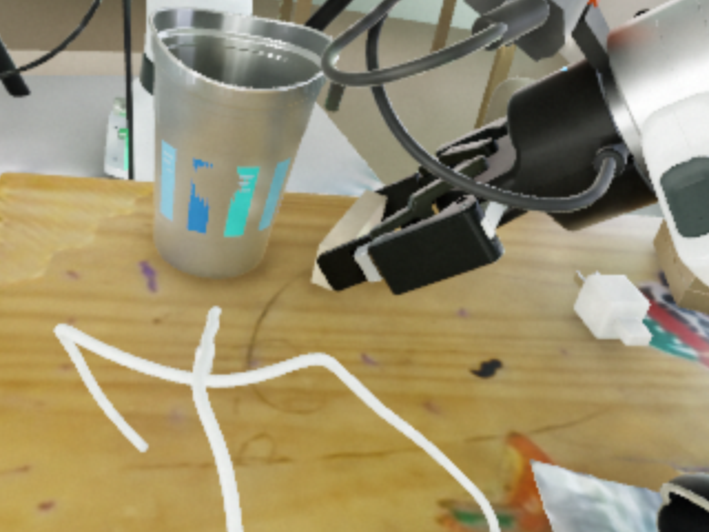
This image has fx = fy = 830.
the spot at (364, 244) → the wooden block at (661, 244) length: 247 millimetres
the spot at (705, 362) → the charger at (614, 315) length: 62 millimetres
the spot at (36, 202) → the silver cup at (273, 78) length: 154 millimetres
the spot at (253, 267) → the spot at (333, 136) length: 713 millimetres
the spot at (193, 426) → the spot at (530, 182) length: 184 millimetres
